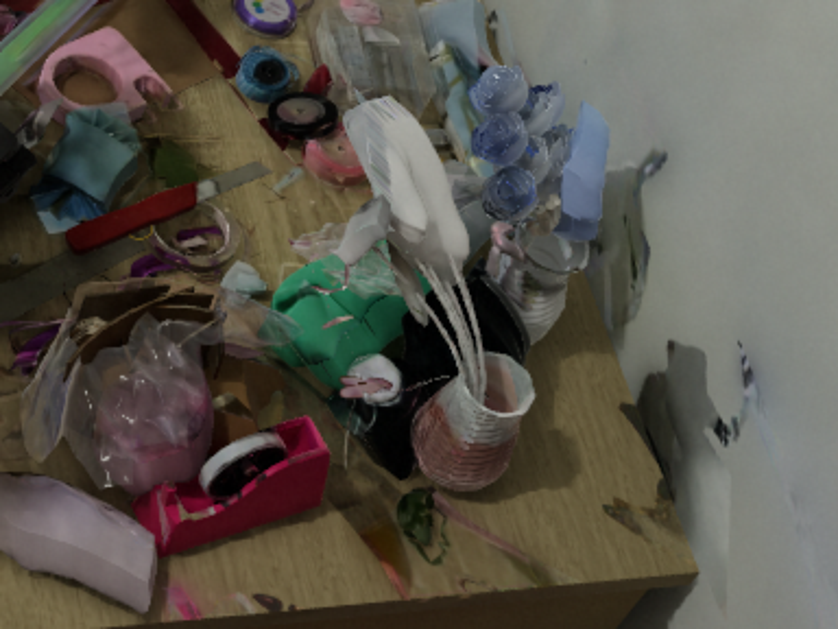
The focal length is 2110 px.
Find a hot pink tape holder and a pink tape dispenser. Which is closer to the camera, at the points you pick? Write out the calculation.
Hot pink tape holder: pixel (276, 499), depth ≈ 184.8 cm
Pink tape dispenser: pixel (132, 70), depth ≈ 210.2 cm
Comparison: 184.8 < 210.2
Answer: hot pink tape holder
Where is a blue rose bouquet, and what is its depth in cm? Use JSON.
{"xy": [548, 175], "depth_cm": 196.5}
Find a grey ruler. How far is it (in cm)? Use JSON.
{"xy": [27, 295], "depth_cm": 191.9}
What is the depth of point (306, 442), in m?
1.855
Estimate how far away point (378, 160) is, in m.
1.772
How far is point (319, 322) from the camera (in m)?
1.949
